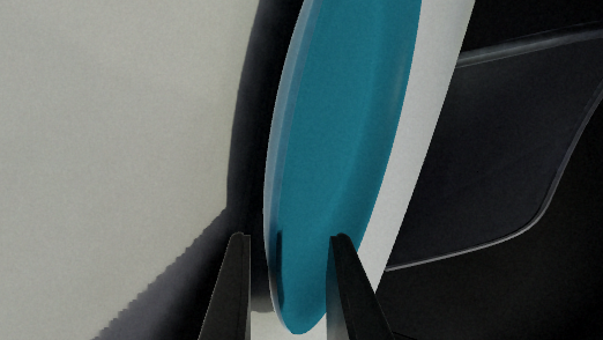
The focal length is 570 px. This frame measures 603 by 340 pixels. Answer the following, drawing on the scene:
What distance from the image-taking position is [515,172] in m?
0.743

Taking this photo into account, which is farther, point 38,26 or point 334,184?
point 334,184

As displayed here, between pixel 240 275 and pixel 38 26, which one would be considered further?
pixel 240 275

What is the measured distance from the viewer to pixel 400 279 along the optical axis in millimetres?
2022

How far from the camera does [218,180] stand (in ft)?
0.277

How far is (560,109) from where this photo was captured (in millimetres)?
632

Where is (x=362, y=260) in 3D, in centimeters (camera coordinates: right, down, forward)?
(2.5, 3.8, 24.0)

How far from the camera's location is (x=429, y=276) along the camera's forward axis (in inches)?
76.18

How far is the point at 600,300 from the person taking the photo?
167.5 cm

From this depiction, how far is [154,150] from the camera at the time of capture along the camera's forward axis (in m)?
0.065

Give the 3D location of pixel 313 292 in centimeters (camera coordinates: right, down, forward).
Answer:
(0.3, 2.9, 13.5)

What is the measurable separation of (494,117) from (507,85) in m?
0.063

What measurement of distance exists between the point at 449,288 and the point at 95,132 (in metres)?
1.999

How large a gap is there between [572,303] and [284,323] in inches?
73.31

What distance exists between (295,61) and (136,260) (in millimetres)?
37

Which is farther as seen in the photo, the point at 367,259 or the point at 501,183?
the point at 501,183

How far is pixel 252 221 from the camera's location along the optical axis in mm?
102

